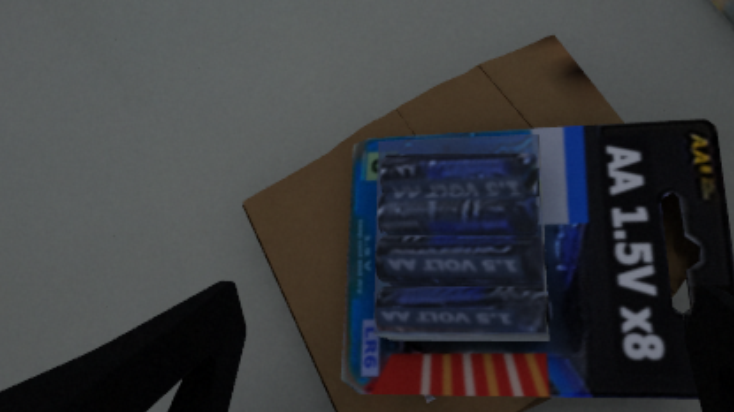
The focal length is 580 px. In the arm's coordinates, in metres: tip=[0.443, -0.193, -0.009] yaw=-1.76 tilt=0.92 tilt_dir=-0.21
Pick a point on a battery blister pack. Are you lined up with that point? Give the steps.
Battery blister pack: at (570, 289)
Spot straight below the gripper: (453, 351)
Error right in the image ≈ 0.037 m
Error up in the image ≈ 0.020 m
Image right, in the arm's axes = (cos(yaw), sin(yaw)) = (cos(-1.76), sin(-1.76)) = (-0.188, -0.982)
Image up, in the arm's axes = (-sin(yaw), cos(yaw)) = (0.982, -0.188)
Move = error right × image right + error up × image up = 0.037 × (-0.188, -0.982) + 0.020 × (0.982, -0.188) = (0.013, -0.040) m
New position = tip + move = (0.443, -0.193) + (0.013, -0.040) = (0.456, -0.233) m
Distance to move = √(0.013² + (-0.040)²) = 0.042 m
Lined up (within 0.02 m)? 0.042 ≥ 0.02, so no
